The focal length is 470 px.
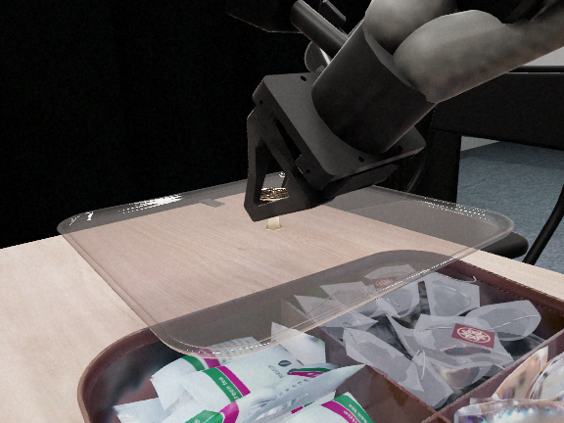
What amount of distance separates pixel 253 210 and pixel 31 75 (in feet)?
3.843

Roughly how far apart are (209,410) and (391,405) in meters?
0.088

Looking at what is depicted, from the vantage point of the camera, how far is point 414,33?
214 millimetres

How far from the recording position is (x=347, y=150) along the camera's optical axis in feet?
0.800

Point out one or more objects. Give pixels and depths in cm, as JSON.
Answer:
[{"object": "grey mesh tea bag", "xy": [400, 369], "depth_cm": 23.3}, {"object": "clear box lid", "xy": [182, 276], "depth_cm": 26.3}]

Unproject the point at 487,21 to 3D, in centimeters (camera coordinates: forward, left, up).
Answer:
(20.6, -9.1, 8.4)

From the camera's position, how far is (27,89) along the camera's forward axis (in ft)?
4.043

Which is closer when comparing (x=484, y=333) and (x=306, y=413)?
(x=306, y=413)

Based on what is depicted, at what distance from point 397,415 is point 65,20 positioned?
134.7 cm

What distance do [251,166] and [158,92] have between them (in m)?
1.415

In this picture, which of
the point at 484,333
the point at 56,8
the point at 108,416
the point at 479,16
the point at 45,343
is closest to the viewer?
the point at 479,16

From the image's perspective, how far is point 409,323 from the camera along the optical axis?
30.2cm

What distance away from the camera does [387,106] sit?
0.742 feet

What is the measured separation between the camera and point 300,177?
0.258 metres

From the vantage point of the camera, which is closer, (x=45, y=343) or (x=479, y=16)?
(x=479, y=16)

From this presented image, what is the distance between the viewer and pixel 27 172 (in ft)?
4.176

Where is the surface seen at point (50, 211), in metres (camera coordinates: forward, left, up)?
(1.337, 0.659, -0.001)

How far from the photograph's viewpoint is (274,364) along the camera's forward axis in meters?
0.263
